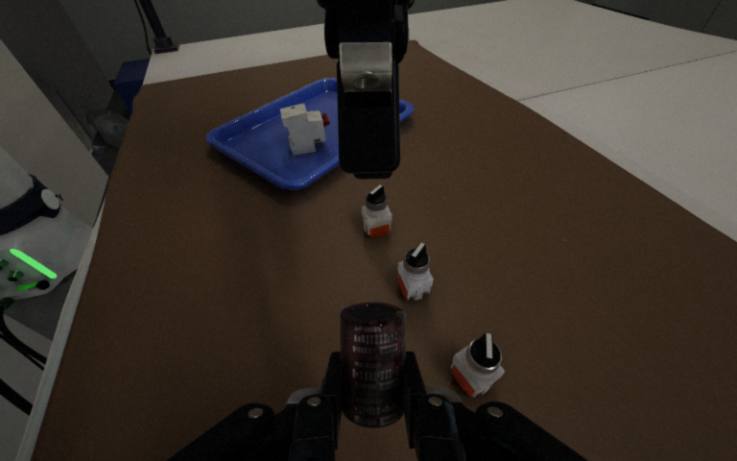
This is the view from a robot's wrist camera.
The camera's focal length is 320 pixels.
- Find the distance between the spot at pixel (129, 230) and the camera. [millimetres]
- ~462 millimetres.
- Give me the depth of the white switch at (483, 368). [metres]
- ~0.257 metres.
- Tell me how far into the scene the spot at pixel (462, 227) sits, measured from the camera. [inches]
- ~17.5 inches.
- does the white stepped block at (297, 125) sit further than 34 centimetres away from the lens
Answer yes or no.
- Yes.
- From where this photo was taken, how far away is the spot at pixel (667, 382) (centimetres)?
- ~30.0 centimetres.
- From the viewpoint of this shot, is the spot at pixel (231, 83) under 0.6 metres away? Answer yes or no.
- No.
